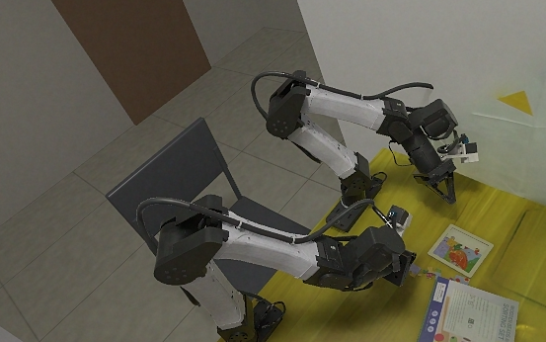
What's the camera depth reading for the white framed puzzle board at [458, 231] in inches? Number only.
35.5
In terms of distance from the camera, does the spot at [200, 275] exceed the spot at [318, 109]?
no
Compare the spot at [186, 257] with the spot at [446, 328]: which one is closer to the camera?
spot at [186, 257]
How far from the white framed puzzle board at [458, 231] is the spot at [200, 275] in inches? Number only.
25.7
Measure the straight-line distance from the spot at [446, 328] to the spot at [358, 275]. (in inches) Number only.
9.9
